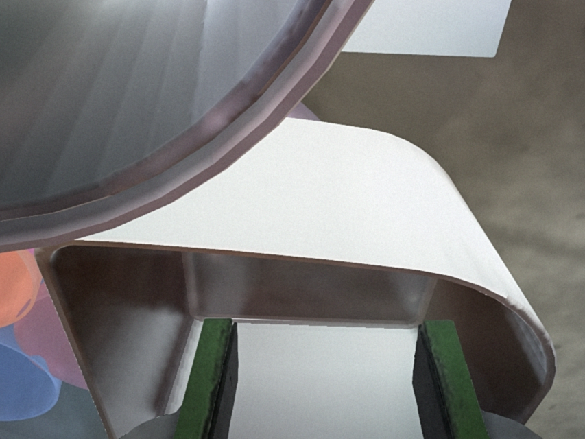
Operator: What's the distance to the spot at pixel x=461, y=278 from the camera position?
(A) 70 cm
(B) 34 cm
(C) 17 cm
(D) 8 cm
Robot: D
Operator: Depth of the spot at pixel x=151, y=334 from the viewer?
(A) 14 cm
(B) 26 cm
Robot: A
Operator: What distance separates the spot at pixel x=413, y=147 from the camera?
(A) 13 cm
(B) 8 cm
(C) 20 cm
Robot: A
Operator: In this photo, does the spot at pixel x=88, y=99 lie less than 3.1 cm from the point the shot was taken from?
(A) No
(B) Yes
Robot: A
